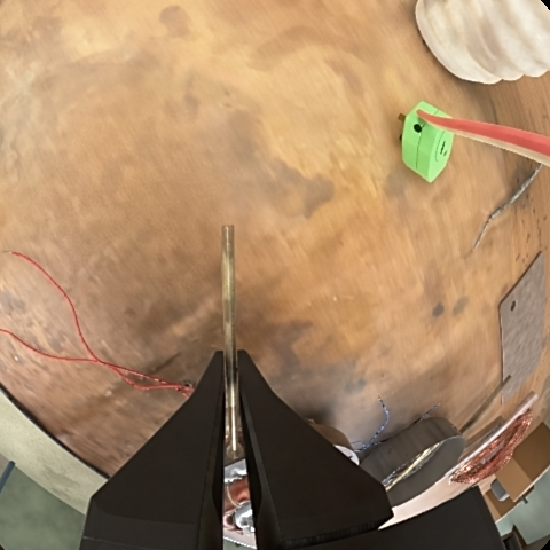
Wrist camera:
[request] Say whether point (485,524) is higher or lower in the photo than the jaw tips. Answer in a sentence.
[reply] Point (485,524) is lower in the photo.
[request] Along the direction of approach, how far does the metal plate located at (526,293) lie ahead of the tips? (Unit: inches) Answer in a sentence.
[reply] Moving straight along its axis, the tool tip reaches the level of the metal plate located at (526,293) after 2.7 inches.
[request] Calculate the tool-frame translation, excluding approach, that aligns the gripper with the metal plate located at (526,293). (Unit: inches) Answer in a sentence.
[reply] The alignment correction needed for the metal plate located at (526,293) in the tool frame is 12.8 inches to the right and 1.2 inches down.
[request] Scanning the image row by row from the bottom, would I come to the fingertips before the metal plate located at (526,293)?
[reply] Yes.
